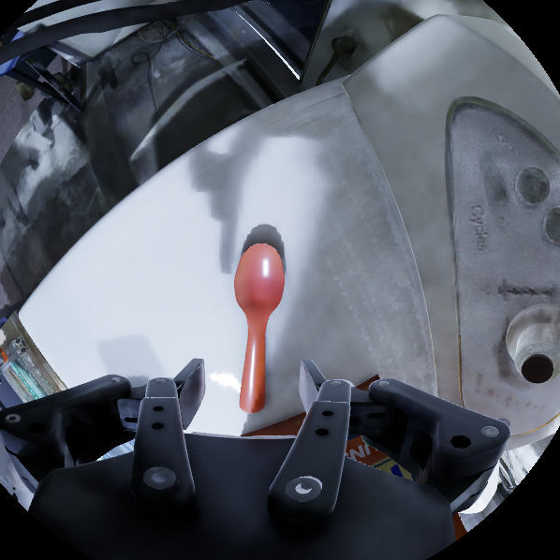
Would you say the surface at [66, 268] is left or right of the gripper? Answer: I'm going with left.
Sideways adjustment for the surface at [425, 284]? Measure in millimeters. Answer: About 141 mm to the right, I think.
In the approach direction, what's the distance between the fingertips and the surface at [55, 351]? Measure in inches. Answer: About 2.5 in.
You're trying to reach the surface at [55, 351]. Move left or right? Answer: The surface at [55, 351]? left.
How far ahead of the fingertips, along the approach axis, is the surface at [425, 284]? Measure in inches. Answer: 1.2 in or so.
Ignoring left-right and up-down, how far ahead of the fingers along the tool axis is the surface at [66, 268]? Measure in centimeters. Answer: Estimated 2.9 cm.
